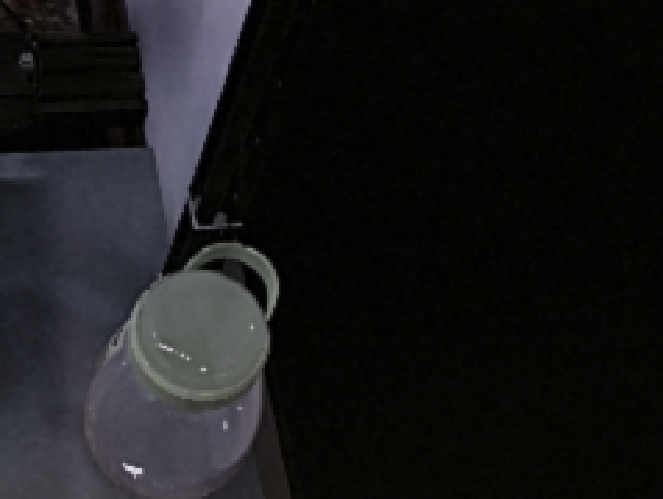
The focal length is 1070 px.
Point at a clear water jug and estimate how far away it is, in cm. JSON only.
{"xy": [132, 436], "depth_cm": 69.9}
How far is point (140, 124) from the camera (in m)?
0.991
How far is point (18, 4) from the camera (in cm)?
101.1
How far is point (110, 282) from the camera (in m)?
0.861
